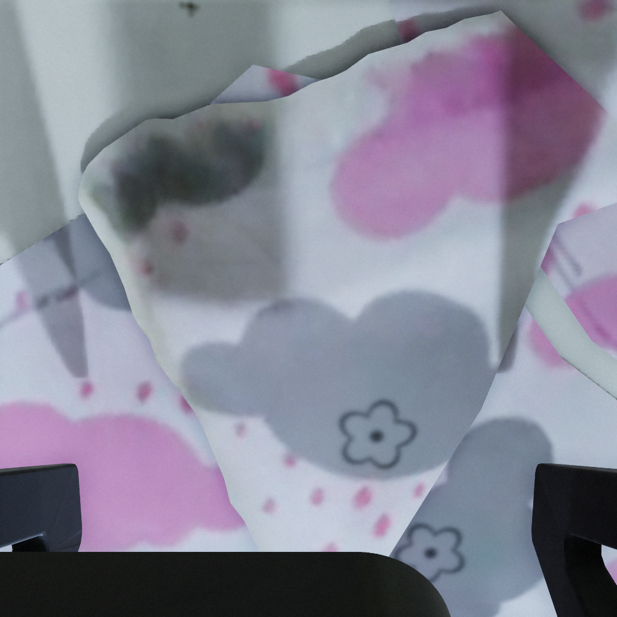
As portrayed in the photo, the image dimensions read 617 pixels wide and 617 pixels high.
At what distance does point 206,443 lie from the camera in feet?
0.455

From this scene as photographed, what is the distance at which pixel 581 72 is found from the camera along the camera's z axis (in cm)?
11.8

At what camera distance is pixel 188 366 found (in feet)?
0.429

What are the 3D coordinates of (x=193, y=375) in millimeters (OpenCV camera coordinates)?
(-22, 13, 131)

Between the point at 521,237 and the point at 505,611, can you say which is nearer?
the point at 521,237

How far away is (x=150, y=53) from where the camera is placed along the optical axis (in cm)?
12.0

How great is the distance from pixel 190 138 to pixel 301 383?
4.9 centimetres

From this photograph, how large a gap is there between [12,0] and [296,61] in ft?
0.161

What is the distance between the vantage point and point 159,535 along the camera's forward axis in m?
0.145

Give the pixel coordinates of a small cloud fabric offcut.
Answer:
(398,258)

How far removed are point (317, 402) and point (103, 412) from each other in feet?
0.139

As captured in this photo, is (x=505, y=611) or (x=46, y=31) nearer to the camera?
(x=46, y=31)

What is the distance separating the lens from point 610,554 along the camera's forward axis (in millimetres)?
146

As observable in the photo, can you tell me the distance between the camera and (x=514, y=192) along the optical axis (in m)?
0.121

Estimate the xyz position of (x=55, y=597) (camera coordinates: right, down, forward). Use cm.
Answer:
(-1.4, 1.6, 3.8)

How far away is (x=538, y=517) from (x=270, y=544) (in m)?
0.055

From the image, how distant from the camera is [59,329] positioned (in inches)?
5.18
